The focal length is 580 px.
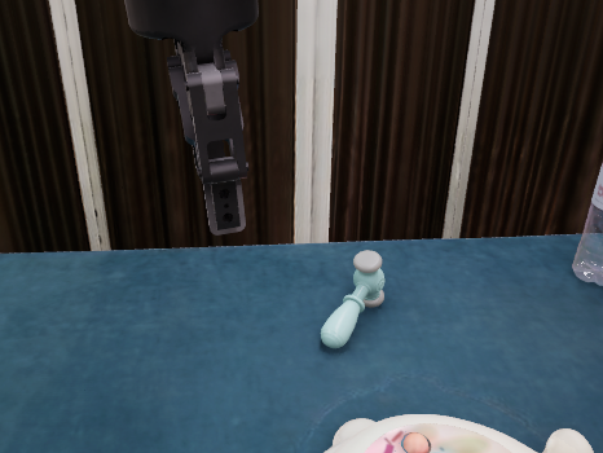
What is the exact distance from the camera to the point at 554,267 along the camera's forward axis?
0.820 metres

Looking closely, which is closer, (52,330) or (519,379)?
(519,379)

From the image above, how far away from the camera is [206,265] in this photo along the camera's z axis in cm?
81.6

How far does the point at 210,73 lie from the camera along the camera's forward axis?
290 millimetres

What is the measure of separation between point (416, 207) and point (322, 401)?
2.865 ft

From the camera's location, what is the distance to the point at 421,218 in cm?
143.6

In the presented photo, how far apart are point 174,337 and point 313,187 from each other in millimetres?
509

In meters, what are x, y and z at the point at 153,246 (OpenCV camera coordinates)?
(-0.334, 0.045, 1.312)

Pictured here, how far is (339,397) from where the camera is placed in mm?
601

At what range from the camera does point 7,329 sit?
692mm

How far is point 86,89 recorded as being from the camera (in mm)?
1177

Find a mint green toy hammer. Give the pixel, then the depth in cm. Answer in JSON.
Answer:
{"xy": [365, 282], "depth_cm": 70.4}

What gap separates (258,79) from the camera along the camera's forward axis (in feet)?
3.425

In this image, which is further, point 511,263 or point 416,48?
point 416,48

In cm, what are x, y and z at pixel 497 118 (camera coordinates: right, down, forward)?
(45.9, -25.3, 136.7)

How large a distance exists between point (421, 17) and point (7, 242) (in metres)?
0.950

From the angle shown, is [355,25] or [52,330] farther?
[355,25]

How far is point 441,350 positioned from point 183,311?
1.029 feet
